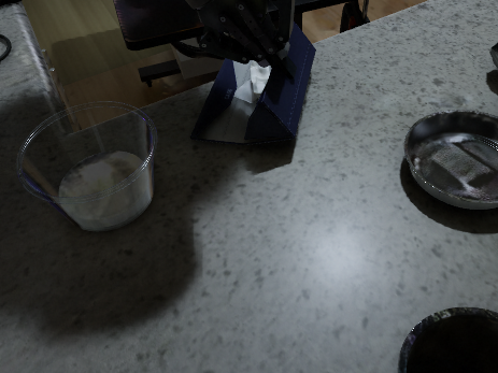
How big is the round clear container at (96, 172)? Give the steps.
Real size: about 12.9 cm
Edges: (16, 159), (153, 170)
Size in pixels = sqrt((153 - 16)^2 + (170 - 159)^2) = 137 px
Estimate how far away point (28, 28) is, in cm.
74.7
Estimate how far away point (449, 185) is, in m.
0.49
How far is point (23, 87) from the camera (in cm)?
64.1
